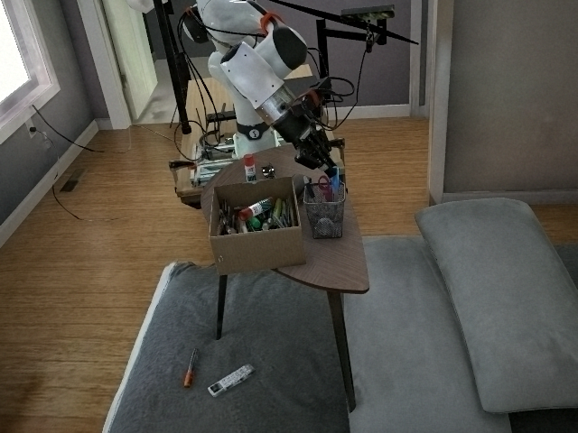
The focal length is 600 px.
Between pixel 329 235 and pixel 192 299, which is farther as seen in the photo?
pixel 192 299

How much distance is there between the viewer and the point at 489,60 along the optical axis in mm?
2780

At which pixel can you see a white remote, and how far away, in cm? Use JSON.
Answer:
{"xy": [237, 373], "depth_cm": 173.3}

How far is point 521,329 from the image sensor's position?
1.455 metres

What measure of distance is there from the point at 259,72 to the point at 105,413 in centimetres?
159.3

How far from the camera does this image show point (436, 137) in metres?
3.007

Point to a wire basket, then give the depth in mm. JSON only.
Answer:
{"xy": [315, 234], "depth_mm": 1460}

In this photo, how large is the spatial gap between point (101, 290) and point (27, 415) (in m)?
0.729

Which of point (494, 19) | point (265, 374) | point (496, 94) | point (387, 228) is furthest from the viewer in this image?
point (387, 228)

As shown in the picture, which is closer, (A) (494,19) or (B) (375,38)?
(B) (375,38)

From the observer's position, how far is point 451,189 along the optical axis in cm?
318.2

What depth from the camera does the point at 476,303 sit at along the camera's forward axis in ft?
5.103

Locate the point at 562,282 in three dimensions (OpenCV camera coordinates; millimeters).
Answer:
(721, 175, 1575)

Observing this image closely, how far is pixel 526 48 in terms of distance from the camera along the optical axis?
2.730 metres

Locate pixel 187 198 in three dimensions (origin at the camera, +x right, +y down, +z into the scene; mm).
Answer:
(-369, -64, 2168)

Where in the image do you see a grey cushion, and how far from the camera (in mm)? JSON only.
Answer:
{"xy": [481, 245], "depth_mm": 1684}

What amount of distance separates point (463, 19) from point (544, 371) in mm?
1810

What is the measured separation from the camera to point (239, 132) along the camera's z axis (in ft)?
6.880

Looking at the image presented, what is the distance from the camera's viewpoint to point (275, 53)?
1.335m

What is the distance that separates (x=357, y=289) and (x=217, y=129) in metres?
1.389
